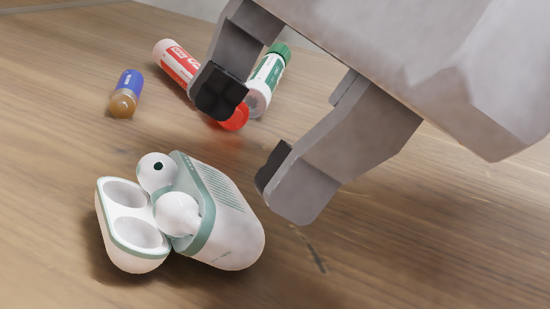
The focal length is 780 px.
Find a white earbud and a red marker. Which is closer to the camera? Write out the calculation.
White earbud: pixel (161, 165), depth ≈ 28.3 cm
Red marker: pixel (165, 58), depth ≈ 47.7 cm
Compare the depths: 28.3 < 47.7
Closer: white earbud
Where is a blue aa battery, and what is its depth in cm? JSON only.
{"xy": [133, 78], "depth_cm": 42.6}
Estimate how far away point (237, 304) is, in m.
0.252
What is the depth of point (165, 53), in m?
0.479
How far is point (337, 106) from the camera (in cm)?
21.4
